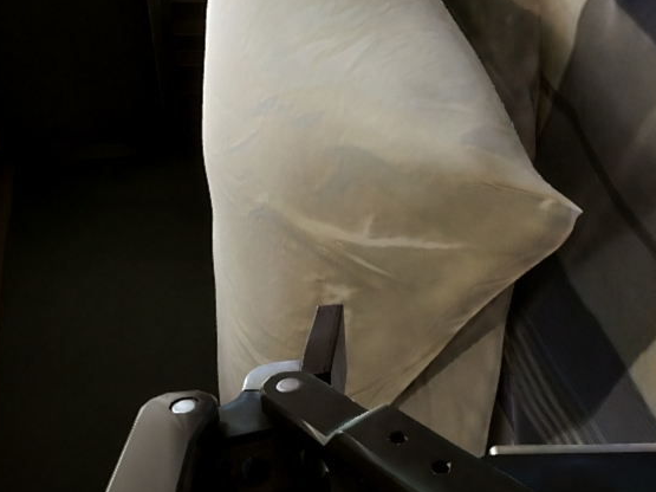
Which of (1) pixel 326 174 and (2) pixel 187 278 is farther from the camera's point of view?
(2) pixel 187 278

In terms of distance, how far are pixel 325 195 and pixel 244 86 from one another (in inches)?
4.83

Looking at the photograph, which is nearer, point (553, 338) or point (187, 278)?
point (553, 338)

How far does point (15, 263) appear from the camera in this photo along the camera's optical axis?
164.6cm

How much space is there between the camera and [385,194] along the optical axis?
0.988ft

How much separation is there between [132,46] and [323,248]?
155.0cm

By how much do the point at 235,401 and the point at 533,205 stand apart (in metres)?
0.170

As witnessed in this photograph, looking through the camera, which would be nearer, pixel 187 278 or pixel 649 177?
pixel 649 177

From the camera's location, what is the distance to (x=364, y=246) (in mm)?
341

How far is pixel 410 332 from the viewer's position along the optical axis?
0.384 meters

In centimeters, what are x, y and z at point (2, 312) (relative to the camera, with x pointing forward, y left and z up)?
(155.4, 83.0, -17.3)

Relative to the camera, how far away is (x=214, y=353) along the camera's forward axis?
1534 mm

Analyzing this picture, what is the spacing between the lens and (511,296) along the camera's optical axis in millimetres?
418

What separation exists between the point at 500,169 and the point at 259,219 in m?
0.228

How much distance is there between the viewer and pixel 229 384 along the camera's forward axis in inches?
25.31

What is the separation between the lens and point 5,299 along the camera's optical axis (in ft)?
5.173

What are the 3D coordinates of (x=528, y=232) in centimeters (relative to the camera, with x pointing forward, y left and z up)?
(25.6, -9.4, 0.6)
